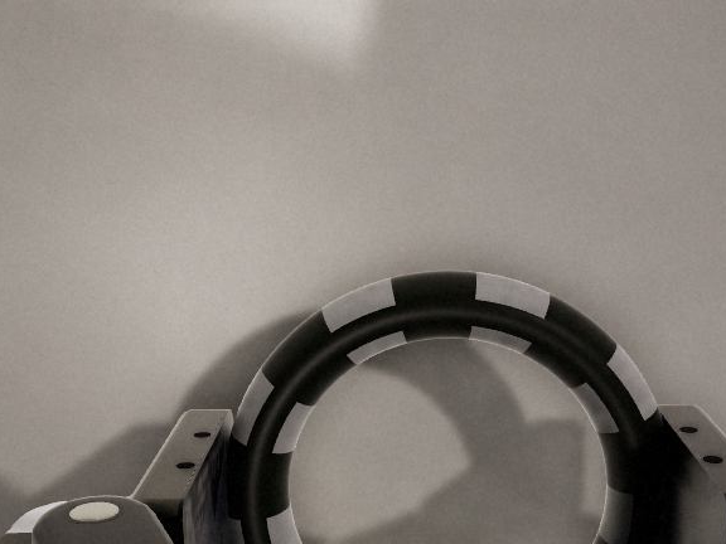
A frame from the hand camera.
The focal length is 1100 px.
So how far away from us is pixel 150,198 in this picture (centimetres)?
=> 16.7
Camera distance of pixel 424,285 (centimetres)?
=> 13.9
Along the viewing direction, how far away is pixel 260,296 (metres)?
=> 0.170
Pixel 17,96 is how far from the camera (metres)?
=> 0.164
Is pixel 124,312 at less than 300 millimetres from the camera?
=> Yep.
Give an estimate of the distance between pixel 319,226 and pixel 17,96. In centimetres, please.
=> 4.9
